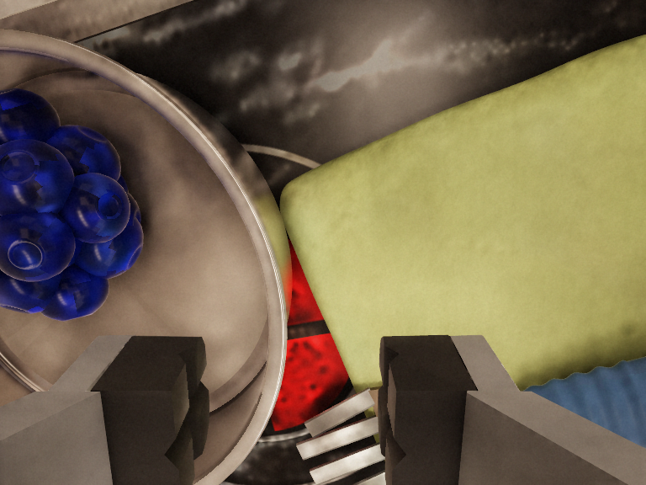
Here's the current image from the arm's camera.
Query: What advance is still needed to bring the fingertips level with the spot at (x=606, y=190)?
Result: ~2.7 cm
Query: Need to align with the spot at (x=363, y=165): what's my horizontal and vertical correction?
Result: 1.3 cm right, 2.7 cm up
Query: if the hand moves 2 cm straight ahead, does it still fall short of the spot at (x=363, y=165)
Yes or no?
Result: yes
